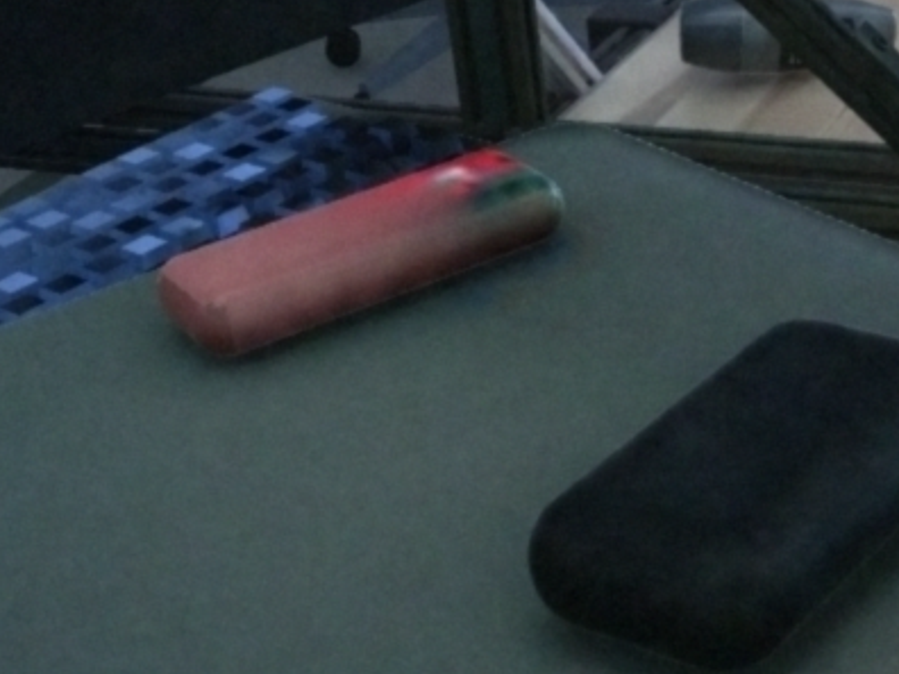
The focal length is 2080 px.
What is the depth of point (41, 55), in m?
0.282
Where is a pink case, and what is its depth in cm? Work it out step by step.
Pixel: (212, 302)
Edge pixels: (170, 318), (551, 180)
Span in pixels = sqrt((551 - 170)^2 + (318 - 180)^2) = 405 px
Actual span ≈ 11.9 cm
Distance from the camera = focal length * actual span / span in pixels = 2080 * 11.9 / 405 = 61.1 cm
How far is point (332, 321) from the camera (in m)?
0.596
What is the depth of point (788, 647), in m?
0.439
